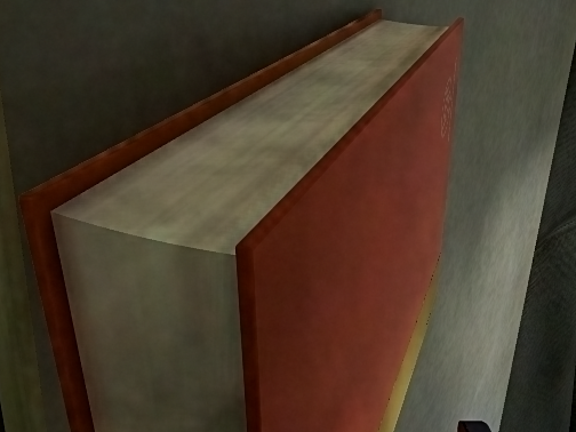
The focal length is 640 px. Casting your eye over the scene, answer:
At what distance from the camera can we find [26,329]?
199 millimetres

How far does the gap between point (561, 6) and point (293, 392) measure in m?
0.507

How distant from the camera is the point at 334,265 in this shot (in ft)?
0.448

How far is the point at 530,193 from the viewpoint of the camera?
594mm

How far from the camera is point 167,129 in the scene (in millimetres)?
140

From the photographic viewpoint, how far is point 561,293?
1.114m

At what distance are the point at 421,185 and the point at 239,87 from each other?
0.097m

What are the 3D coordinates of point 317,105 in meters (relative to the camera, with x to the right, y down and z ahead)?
(0.008, -0.030, 0.174)

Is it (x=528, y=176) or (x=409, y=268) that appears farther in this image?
(x=528, y=176)

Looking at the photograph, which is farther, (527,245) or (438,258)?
(527,245)

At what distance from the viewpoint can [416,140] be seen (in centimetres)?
21.6

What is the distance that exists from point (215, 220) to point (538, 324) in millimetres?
1069

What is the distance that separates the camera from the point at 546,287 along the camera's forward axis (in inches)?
41.62

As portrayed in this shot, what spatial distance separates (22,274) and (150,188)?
0.094 metres

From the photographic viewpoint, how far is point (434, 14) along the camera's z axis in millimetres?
356

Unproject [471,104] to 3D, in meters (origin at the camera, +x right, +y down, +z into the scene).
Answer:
(0.124, -0.075, 0.429)

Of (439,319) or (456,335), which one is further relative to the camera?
(456,335)
